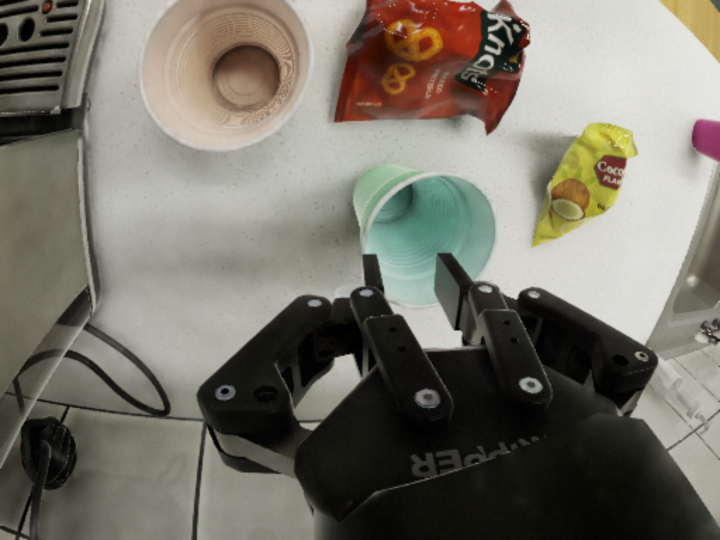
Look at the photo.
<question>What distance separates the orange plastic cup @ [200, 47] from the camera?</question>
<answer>192 mm</answer>
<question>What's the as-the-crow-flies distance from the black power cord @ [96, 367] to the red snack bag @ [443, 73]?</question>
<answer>401 mm</answer>
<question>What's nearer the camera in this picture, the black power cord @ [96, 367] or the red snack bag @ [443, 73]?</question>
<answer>The red snack bag</answer>
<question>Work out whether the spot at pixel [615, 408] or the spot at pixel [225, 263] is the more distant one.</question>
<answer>The spot at pixel [225, 263]</answer>
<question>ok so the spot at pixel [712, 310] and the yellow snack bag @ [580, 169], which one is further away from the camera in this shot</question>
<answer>The spot at pixel [712, 310]</answer>
